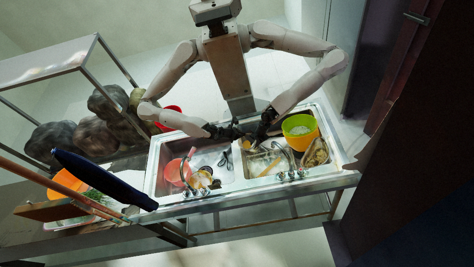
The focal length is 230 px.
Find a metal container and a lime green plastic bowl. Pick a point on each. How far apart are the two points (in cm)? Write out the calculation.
Metal container: at (320, 141), depth ≈ 134.0 cm
Lime green plastic bowl: at (305, 124), depth ≈ 149.3 cm
Gap in the image plane ≈ 11.3 cm
Depth gap = 149.3 - 134.0 = 15.3 cm
Straight-line distance = √(gap in the image plane² + depth gap²) = √(11.3² + 15.3²) = 19.0 cm
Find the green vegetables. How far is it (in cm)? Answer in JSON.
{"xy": [92, 193], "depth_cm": 132.3}
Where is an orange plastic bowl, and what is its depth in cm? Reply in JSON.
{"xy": [295, 142], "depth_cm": 135.9}
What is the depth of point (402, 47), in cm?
136.9
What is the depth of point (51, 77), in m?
1.626
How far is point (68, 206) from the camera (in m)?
1.031
